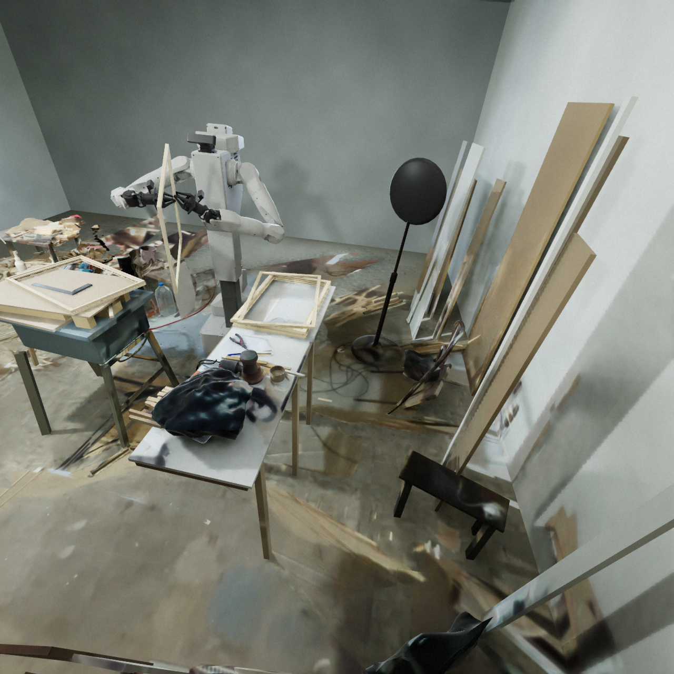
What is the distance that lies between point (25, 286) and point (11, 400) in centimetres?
110.6

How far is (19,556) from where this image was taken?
1654mm

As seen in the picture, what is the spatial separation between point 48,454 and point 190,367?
40.78 inches

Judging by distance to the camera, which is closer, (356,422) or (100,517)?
(100,517)

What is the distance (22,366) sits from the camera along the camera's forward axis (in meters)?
1.98

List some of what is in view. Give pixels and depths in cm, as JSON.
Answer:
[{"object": "black cloth", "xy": [191, 410], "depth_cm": 124.4}]

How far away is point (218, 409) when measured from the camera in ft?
4.09

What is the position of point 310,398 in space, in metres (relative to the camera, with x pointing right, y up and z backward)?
(-0.175, -0.415, -2.275)

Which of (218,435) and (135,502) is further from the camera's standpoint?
(135,502)

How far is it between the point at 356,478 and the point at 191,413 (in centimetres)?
125.7

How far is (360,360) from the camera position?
10.024 ft

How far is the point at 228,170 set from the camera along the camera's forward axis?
2.16m

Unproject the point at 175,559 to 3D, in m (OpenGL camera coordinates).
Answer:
(-0.806, -1.113, -1.692)

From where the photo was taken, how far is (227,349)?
173.9cm

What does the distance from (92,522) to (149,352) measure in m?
1.45

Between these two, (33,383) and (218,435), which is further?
(33,383)

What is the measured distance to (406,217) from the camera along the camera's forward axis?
8.279ft

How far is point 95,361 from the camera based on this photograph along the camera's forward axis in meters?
1.93
